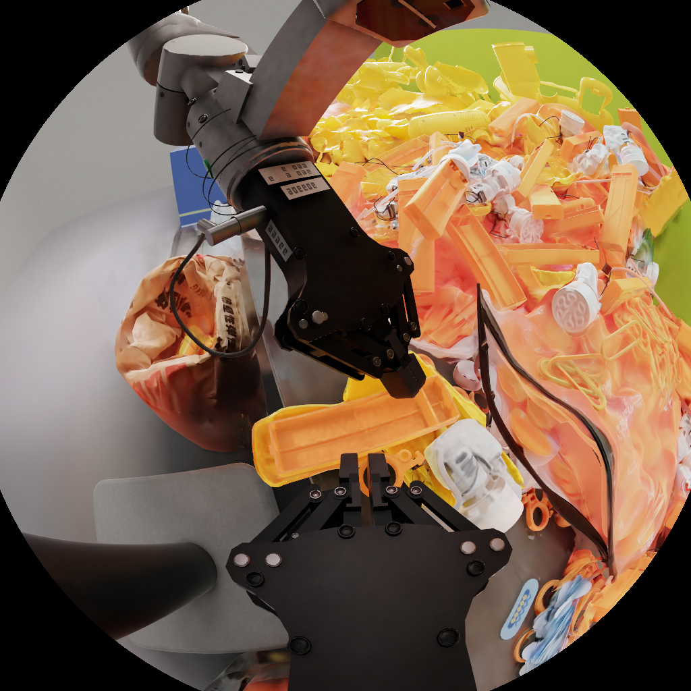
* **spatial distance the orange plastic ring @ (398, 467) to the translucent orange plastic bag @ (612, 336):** 19 centimeters.
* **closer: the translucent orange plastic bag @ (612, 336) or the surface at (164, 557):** The translucent orange plastic bag @ (612, 336).
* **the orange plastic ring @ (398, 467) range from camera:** 12 centimeters.
